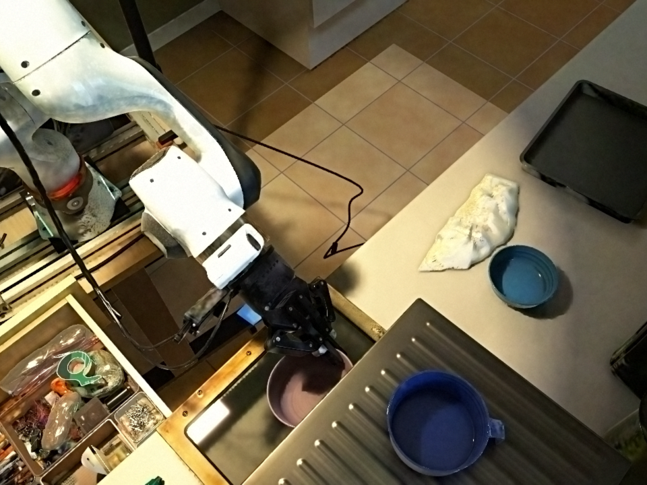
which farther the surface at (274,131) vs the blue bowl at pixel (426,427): surface at (274,131)
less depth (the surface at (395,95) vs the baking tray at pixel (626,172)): baking tray at pixel (626,172)
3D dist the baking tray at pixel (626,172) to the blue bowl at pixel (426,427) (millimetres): 777
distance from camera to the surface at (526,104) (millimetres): 1271
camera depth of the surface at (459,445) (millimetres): 653
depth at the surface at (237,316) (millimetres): 1921
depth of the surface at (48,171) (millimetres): 1074
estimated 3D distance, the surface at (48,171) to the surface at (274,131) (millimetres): 1486
